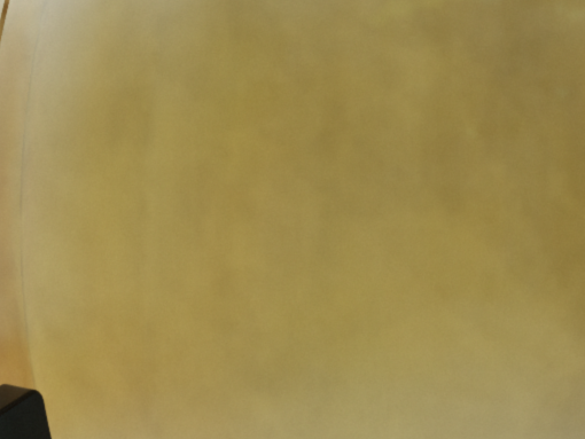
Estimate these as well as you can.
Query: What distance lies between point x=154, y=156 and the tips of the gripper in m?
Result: about 0.065 m
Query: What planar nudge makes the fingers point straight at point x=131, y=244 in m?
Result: left: 0.045 m, then up: 0.029 m
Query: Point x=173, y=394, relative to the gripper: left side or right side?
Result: left
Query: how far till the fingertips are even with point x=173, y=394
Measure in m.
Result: about 0.020 m
